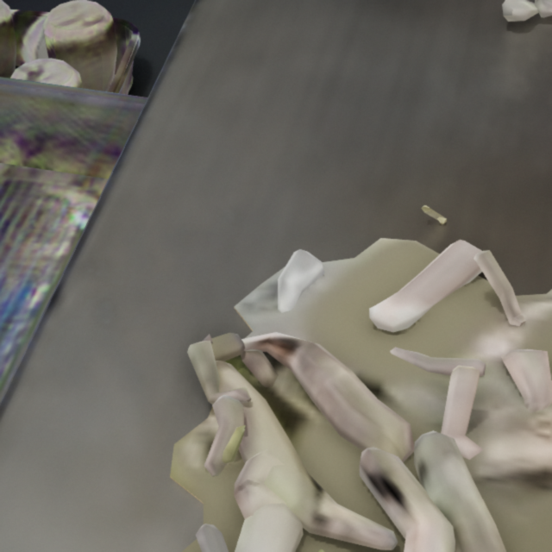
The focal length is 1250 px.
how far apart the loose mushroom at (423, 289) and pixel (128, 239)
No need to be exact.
The distance is about 4 inches.

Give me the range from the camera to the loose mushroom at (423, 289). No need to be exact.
Maybe 14 inches.

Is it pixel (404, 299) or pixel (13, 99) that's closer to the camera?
The closer one is pixel (404, 299).

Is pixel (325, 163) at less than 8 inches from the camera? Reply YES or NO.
NO

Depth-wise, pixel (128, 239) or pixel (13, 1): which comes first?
Going with pixel (128, 239).

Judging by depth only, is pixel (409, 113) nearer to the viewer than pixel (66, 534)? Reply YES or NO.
NO

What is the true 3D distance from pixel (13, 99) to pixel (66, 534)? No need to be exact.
That's roughly 17 inches.

